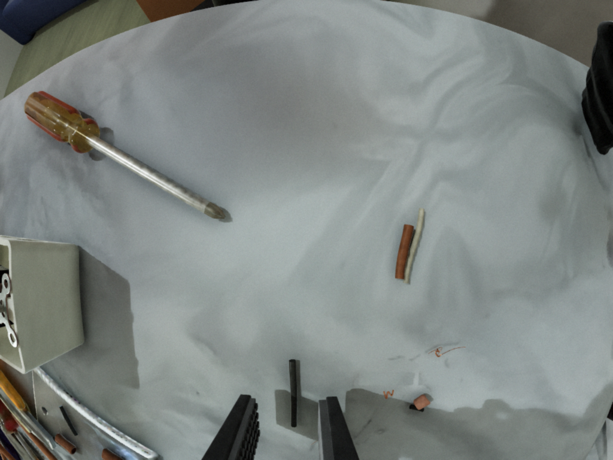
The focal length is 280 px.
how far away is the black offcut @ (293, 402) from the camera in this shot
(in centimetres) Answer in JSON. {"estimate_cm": 11.0}
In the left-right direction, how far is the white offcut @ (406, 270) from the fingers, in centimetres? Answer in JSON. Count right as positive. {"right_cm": 5.1}
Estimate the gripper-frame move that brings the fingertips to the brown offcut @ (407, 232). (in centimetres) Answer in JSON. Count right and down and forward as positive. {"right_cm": 5.0, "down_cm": -7.7, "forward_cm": 1.5}
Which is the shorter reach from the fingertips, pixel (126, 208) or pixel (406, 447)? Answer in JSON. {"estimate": "pixel (406, 447)"}
